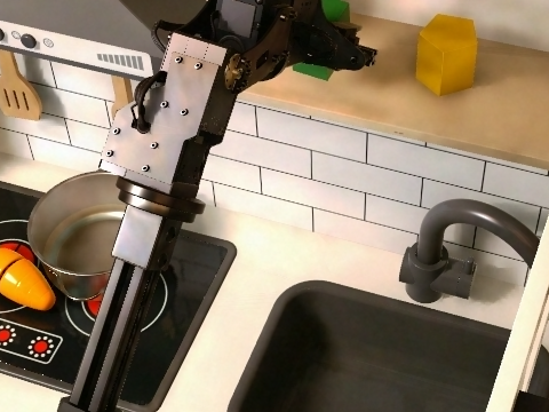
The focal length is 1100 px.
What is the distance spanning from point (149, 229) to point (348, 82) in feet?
0.790

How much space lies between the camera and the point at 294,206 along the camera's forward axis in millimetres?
1002

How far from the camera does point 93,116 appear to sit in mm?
1012

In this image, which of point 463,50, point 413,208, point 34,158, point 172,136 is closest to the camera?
point 172,136

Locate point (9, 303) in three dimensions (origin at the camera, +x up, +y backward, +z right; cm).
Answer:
(-8.7, -97.8, -23.5)

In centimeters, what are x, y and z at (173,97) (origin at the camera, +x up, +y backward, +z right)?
(5.6, -57.2, -5.3)

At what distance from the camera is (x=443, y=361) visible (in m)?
0.969

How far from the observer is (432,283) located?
0.937 metres

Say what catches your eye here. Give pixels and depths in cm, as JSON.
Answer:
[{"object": "toy carrot", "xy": [14, 285], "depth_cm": 95.3}, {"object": "tap lever", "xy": [471, 268], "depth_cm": 92.1}, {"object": "wooden slotted spatula", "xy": [9, 90], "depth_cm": 99.1}, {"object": "yellow block", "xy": [437, 61], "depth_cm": 73.2}, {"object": "faucet", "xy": [461, 212], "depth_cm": 85.4}]

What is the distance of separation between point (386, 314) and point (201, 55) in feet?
1.467

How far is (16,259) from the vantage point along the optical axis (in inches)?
38.02

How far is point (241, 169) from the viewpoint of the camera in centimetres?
99.1

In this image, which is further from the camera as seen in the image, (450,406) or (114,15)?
(450,406)

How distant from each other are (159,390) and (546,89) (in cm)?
39.8

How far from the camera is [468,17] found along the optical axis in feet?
2.558

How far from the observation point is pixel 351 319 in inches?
38.56

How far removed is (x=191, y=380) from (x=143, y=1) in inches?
12.78

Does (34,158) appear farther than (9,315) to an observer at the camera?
Yes
